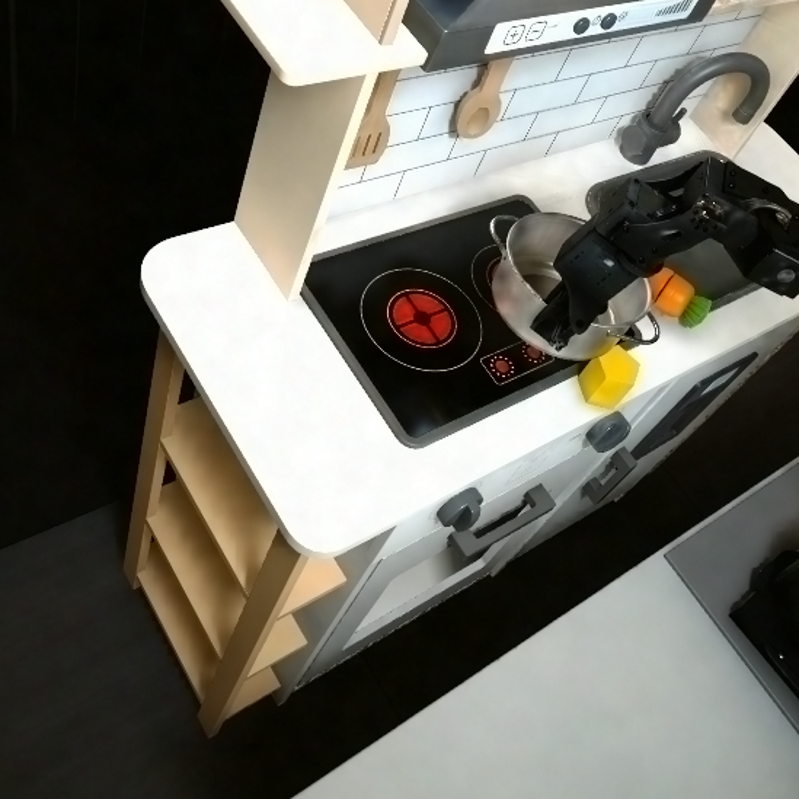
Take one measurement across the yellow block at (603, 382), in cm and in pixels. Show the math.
Actual size ≈ 5.4 cm
Edge pixels: (586, 403), (628, 354)
Apparent size = √((628 - 586)² + (403 - 354)²) = 65 px
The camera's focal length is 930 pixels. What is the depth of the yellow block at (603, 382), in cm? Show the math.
Distance = focal length × actual size / apparent size = 930 × 5.4 / 65 = 77.3 cm
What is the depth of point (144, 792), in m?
1.01
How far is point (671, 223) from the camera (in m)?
0.56
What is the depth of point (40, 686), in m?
1.04
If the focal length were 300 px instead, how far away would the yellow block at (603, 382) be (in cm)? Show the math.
Distance = focal length × actual size / apparent size = 300 × 5.4 / 65 = 24.9 cm
